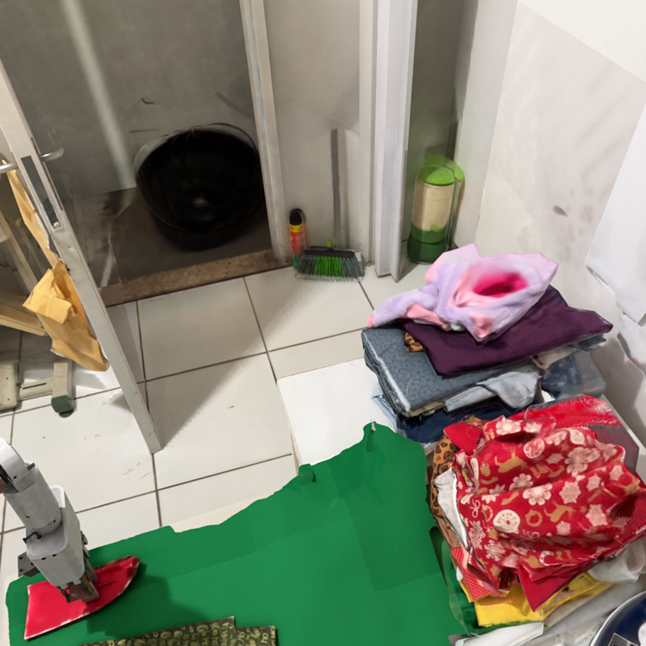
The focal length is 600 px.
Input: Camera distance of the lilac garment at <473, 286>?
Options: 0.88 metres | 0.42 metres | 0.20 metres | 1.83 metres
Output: 0.88 metres
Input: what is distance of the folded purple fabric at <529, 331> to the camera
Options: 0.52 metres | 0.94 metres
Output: 0.94 metres
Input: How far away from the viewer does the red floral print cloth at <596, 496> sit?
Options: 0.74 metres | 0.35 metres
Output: 0.74 metres
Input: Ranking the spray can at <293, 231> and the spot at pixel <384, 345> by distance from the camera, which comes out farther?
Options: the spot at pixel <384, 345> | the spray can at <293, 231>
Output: the spray can at <293, 231>
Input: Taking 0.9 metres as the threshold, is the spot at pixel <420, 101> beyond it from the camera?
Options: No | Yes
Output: Yes
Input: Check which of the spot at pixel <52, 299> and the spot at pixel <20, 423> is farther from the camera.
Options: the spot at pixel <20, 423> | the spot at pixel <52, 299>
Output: the spot at pixel <20, 423>
